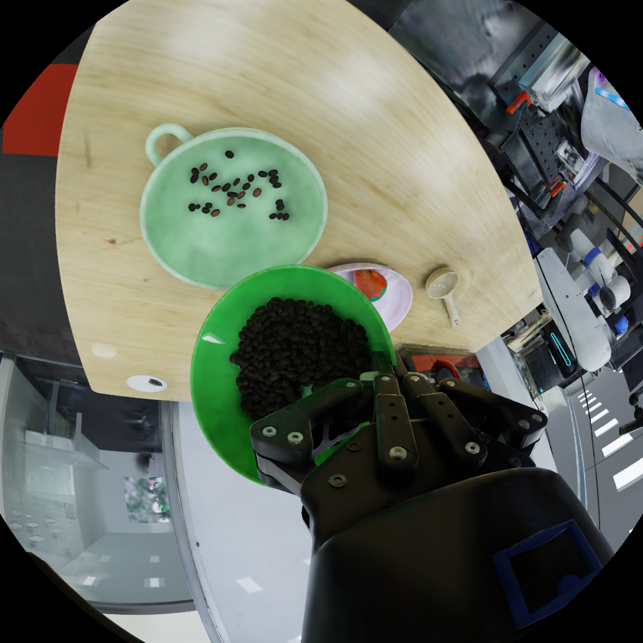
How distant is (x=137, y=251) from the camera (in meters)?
0.225

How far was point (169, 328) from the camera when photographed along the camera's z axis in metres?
0.342

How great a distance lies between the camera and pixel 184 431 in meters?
0.585

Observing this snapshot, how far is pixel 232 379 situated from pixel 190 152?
0.658ft

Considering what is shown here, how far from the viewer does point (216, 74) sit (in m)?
0.119

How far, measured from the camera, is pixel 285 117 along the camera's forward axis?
0.546 feet

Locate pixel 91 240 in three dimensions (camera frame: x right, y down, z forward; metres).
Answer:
(-0.245, -0.087, 0.189)

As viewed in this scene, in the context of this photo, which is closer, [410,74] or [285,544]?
[410,74]

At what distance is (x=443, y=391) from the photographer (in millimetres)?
114

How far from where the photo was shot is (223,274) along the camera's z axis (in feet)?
0.813

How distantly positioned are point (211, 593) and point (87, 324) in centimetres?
68.3

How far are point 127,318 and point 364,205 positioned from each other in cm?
35.1

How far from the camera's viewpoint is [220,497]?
0.533 metres

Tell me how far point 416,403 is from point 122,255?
307 millimetres

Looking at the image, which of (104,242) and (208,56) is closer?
(208,56)

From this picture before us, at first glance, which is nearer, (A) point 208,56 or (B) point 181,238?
(A) point 208,56

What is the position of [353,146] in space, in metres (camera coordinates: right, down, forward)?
(0.030, -0.165, 0.203)
